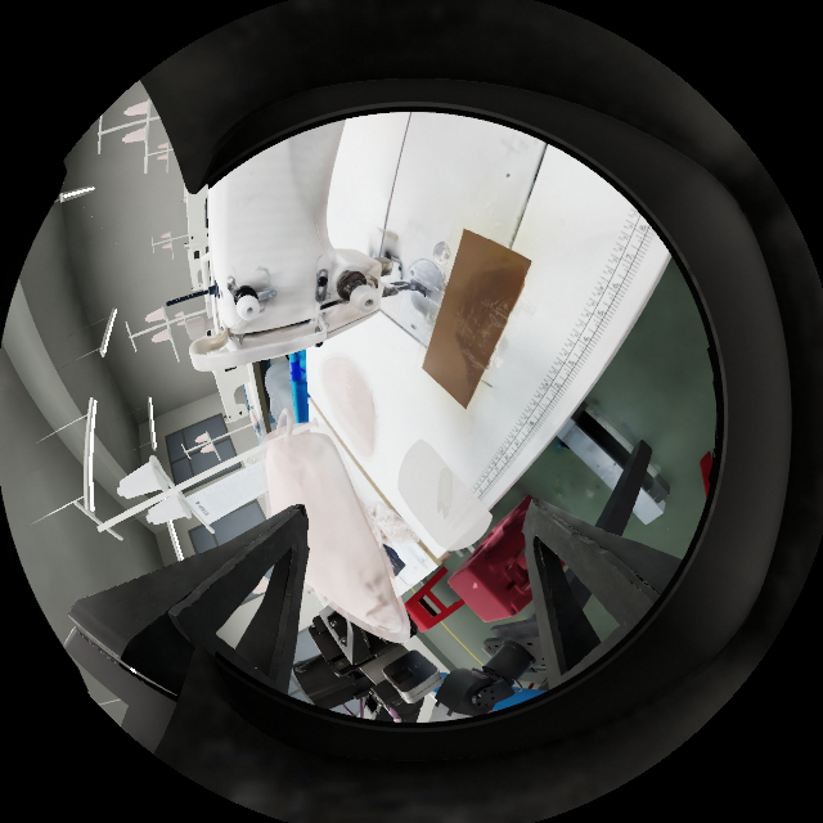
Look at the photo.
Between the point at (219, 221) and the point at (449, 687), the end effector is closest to the point at (219, 221).
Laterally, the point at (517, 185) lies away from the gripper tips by 0.09 meters right.
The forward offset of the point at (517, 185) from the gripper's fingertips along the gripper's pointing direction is 0.18 meters.
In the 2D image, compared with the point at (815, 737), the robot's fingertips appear higher.
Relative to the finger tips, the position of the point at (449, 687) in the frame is lower.
